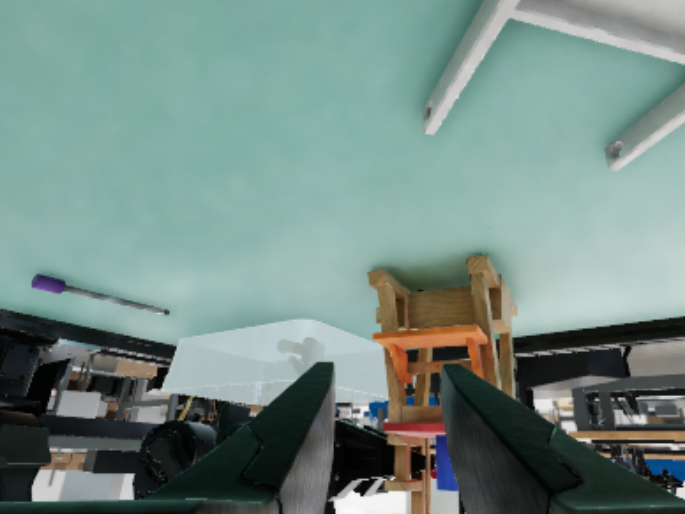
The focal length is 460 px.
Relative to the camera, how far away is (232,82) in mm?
186

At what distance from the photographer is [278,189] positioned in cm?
26.0

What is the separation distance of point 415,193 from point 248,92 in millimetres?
107

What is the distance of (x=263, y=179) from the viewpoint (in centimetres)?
25.1

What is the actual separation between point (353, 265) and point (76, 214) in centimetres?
19.0

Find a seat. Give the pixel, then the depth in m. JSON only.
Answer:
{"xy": [412, 430], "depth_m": 0.305}

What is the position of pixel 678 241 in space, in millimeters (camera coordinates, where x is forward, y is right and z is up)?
(289, 217, 10)

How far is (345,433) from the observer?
1.253 ft

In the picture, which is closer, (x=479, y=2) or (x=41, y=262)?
(x=479, y=2)

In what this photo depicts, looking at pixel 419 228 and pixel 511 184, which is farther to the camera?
pixel 419 228

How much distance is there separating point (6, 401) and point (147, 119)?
476 mm

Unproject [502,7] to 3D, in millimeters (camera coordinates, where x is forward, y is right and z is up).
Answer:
(134, 47, 73)

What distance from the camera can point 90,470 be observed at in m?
1.059

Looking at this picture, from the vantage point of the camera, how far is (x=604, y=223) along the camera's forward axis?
274 mm

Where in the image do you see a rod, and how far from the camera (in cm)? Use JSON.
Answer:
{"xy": [39, 283], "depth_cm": 40.4}

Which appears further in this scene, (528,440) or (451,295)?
(451,295)

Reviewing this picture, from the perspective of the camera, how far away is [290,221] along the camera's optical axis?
0.967 feet

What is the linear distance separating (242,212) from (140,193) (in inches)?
2.30

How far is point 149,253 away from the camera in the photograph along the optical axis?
35.6 cm
